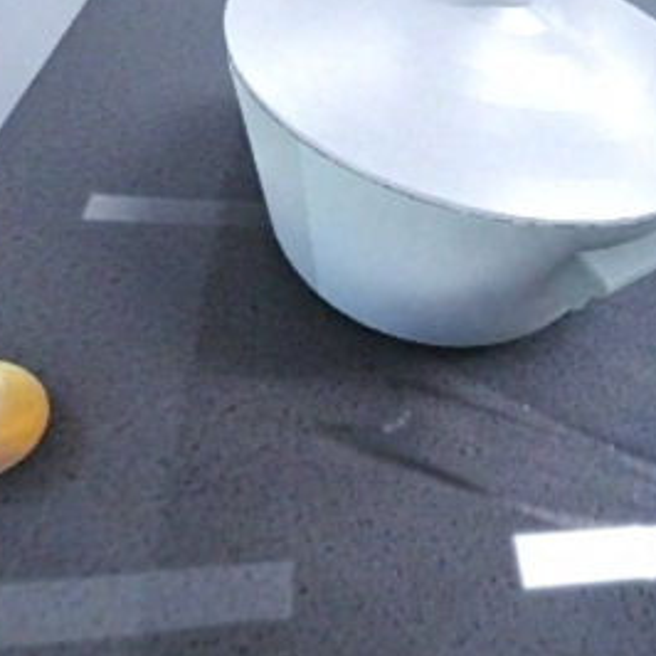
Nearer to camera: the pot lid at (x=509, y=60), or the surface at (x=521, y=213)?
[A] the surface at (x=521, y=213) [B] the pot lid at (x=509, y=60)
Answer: [A]
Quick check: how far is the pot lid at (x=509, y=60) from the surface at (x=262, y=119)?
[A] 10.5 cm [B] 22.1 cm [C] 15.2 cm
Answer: [A]
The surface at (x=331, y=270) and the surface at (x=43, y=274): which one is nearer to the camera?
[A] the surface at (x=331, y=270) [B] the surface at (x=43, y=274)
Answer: [A]
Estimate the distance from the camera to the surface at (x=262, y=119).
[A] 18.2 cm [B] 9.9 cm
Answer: [A]
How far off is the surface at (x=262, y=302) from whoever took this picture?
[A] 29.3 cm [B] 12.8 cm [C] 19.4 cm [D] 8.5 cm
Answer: [A]
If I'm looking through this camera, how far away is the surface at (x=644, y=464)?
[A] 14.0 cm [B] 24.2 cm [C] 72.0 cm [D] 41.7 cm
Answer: [B]
